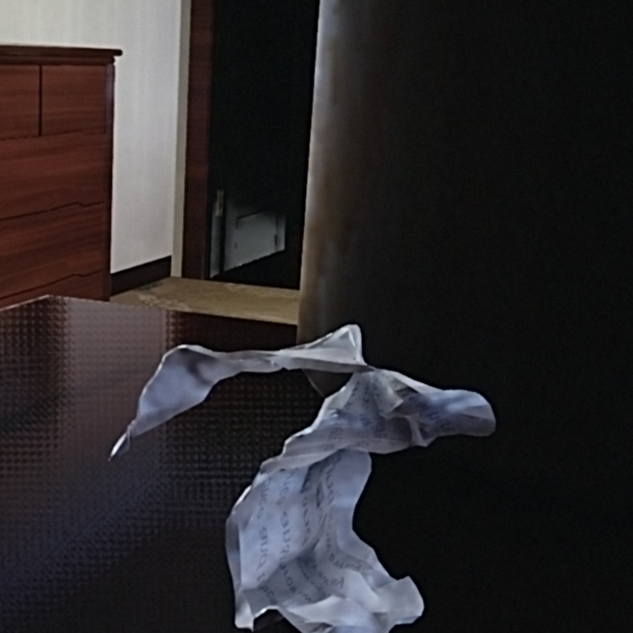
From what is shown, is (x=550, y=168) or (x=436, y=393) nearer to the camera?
(x=436, y=393)

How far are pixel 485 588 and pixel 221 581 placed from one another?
0.153 feet

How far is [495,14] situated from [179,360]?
96mm

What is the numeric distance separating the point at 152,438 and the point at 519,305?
10.8 centimetres

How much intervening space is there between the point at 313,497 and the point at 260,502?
0.035 feet

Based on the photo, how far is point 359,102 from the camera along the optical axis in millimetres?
291

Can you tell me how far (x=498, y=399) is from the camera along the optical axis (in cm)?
26.3

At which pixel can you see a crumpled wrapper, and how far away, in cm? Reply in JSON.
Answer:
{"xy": [275, 575], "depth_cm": 22.9}

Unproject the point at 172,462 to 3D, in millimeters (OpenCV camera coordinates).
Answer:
(-32, 32, 311)

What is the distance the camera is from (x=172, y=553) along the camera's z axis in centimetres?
25.6

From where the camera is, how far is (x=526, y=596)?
244 millimetres

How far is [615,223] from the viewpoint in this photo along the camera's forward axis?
246 mm

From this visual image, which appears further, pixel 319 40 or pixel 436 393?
pixel 319 40

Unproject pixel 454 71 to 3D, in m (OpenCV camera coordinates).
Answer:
(0.026, -0.046, 0.264)

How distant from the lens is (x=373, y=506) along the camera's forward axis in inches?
11.37

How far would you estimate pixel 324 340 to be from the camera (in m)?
0.209

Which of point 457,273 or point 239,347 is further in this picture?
point 239,347

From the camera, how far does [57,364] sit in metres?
0.398
